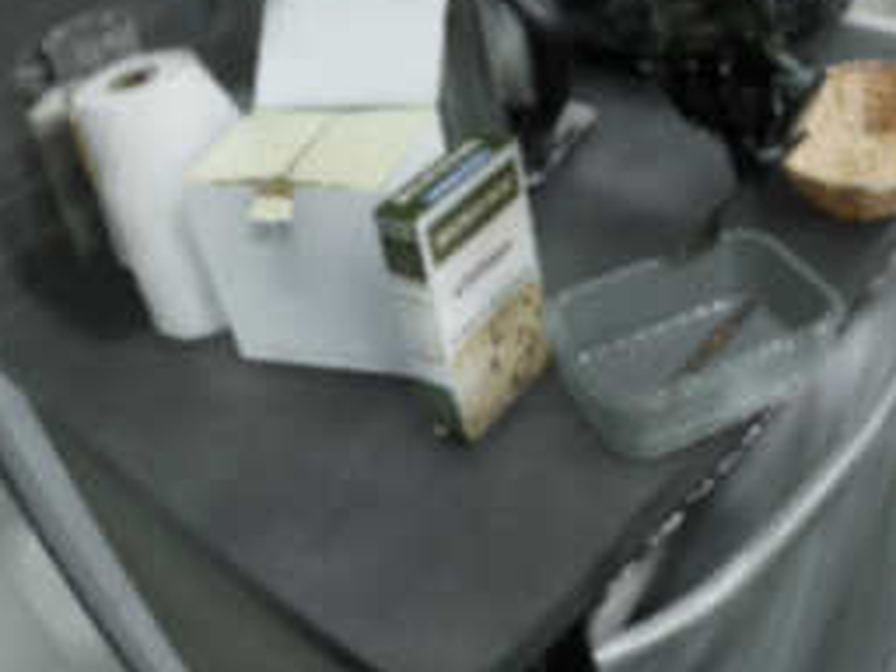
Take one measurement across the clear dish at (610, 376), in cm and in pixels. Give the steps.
True span ≈ 17.9 cm
Edges: (570, 390), (825, 281)
Apparent span = sqrt((825 - 570)^2 + (390 - 281)^2) = 277 px
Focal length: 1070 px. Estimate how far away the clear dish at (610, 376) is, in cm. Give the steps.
Distance from the camera = focal length * true span / apparent span = 1070 * 17.9 / 277 = 69.1 cm
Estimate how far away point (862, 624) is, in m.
1.128
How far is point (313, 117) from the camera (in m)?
0.758
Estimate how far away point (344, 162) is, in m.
0.693
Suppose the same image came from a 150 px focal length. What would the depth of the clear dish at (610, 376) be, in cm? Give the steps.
Distance from the camera = focal length * true span / apparent span = 150 * 17.9 / 277 = 9.7 cm
